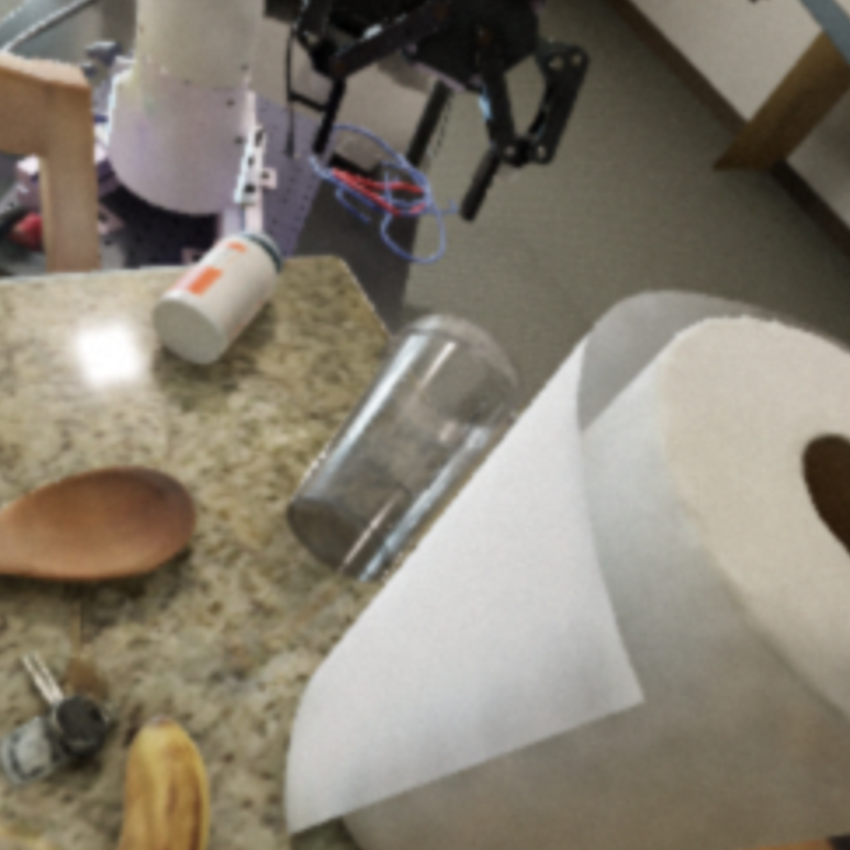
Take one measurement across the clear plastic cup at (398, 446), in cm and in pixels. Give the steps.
Actual size ≈ 17.4 cm
Endpoints: (310, 552), (491, 336)
Size in the image = √((491 − 310)² + (552 − 336)²) = 282 px
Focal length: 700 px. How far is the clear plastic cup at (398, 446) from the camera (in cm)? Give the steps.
Depth = focal length × actual size / size in the image = 700 × 17.4 / 282 = 43.2 cm
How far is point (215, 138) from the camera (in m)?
0.738
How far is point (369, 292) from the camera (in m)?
0.932
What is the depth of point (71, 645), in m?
0.351
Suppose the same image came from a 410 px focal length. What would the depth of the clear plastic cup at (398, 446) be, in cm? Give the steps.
Depth = focal length × actual size / size in the image = 410 × 17.4 / 282 = 25.3 cm
